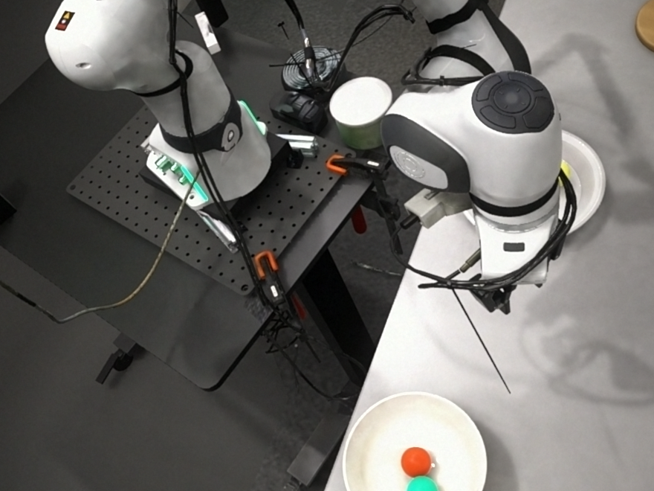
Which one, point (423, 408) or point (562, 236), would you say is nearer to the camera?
point (562, 236)

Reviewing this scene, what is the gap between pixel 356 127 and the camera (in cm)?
111.0

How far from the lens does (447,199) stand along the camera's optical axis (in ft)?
2.498

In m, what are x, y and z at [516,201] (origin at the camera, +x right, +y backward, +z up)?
(0.178, -0.645, 0.042)

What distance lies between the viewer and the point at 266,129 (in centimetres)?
114.8

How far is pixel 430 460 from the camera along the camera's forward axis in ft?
2.899

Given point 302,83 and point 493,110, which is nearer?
point 493,110

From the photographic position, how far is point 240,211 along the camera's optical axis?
1102 millimetres

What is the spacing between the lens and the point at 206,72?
934mm

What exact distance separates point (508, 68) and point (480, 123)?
12.6cm

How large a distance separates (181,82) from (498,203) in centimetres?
45.8

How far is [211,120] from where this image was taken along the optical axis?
3.211 ft

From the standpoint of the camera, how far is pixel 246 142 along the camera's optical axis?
41.49 inches

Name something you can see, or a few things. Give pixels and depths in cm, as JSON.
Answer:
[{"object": "black rounded box", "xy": [299, 106], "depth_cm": 119.4}, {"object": "red ball", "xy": [418, 465], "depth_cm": 87.1}]

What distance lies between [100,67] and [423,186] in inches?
15.61

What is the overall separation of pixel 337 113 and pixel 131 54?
1.296 feet

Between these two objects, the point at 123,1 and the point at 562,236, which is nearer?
the point at 562,236

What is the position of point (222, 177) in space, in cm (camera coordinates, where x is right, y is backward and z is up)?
(-15.9, -105.9, 10.4)
